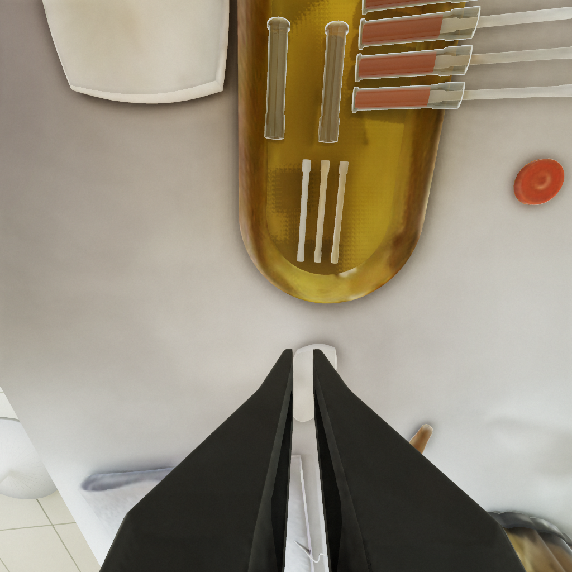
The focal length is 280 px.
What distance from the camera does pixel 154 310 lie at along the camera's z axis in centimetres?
16.8

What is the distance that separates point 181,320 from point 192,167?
86 mm

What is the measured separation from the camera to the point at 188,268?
16.0 centimetres

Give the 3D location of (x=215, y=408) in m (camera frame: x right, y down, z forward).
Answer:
(-0.047, 0.082, 0.189)

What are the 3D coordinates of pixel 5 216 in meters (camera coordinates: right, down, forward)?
(-0.151, -0.037, 0.153)

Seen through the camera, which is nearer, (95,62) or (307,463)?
(95,62)

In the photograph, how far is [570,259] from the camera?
15.4 centimetres

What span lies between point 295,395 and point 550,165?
0.180 m

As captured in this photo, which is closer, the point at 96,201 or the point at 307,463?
the point at 96,201

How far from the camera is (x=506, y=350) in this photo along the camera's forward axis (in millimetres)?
171

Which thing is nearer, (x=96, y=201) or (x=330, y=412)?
(x=330, y=412)

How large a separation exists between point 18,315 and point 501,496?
1.146ft

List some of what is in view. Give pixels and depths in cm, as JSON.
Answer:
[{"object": "orange cap", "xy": [527, 189], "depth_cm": 14.0}, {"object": "red filled tube", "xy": [400, 98], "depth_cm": 11.8}, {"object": "transparent grey tube", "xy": [277, 40], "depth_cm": 11.7}, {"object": "white stick", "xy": [305, 198], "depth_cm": 14.1}, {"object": "cream stick", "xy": [342, 180], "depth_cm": 13.8}]

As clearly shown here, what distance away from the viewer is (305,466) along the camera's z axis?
20.2 cm

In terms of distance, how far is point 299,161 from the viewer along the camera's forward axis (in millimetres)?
140

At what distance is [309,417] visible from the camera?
182 millimetres

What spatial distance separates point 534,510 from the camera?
0.693 ft

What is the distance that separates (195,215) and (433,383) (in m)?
0.175
